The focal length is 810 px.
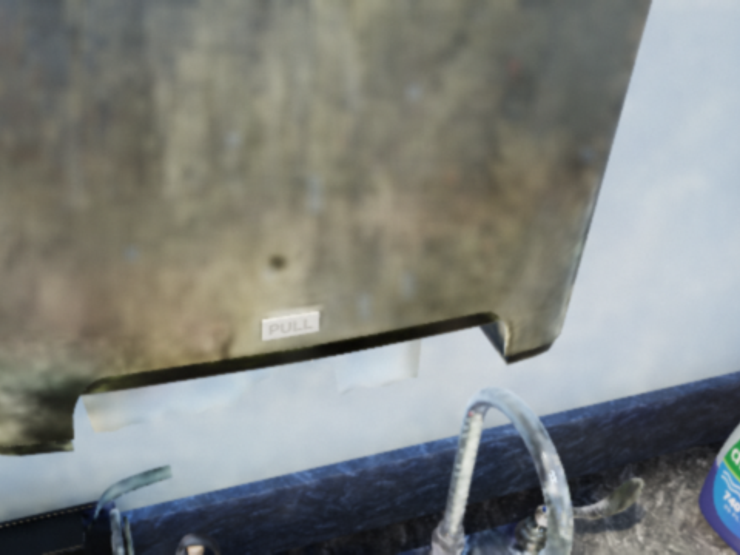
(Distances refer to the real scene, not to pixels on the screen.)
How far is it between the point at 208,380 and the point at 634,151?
0.42m

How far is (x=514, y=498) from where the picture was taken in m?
0.89

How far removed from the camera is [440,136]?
0.33 metres

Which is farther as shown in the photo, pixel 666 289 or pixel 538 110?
pixel 666 289

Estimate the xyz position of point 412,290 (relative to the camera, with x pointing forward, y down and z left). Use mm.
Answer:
(377, 6, -19)

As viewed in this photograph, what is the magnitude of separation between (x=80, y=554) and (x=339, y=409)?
253mm

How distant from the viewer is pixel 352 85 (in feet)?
0.99

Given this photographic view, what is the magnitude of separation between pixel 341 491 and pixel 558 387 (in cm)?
24.6

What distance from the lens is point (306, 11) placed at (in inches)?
10.98

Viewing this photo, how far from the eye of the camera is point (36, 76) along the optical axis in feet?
0.86

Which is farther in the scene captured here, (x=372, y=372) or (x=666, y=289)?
(x=666, y=289)

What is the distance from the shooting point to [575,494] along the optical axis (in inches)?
35.63

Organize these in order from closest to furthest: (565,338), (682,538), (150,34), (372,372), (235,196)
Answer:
(150,34) → (235,196) → (372,372) → (565,338) → (682,538)

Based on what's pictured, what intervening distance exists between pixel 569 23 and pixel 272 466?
54.8 centimetres

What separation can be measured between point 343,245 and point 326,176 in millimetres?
36

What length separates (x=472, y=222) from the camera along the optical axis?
365 millimetres

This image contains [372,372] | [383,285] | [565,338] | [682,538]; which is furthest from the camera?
[682,538]

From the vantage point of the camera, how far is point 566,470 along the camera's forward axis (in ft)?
2.98

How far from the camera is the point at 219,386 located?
447 mm

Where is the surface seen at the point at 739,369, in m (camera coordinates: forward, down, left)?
(0.940, 0.104, -0.417)

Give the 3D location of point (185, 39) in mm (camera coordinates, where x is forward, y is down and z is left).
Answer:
(271, -80, 62)

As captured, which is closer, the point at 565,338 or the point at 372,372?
the point at 372,372

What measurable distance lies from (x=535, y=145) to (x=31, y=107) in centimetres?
20.3
